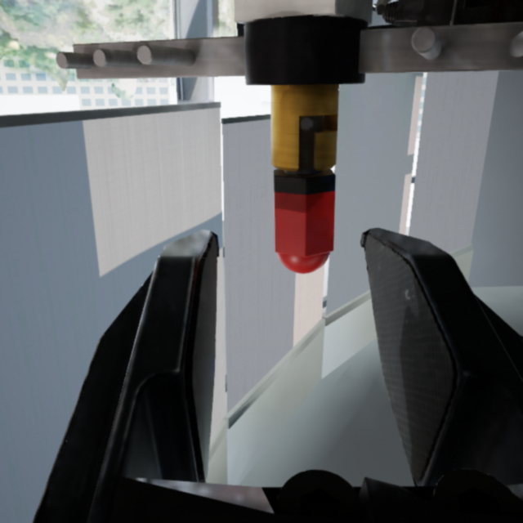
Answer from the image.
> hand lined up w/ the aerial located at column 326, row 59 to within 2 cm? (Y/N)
N.
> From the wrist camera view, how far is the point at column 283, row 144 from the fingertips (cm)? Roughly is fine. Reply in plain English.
Straight-line range from the fingertips to the point at column 283, row 144: 2 cm.
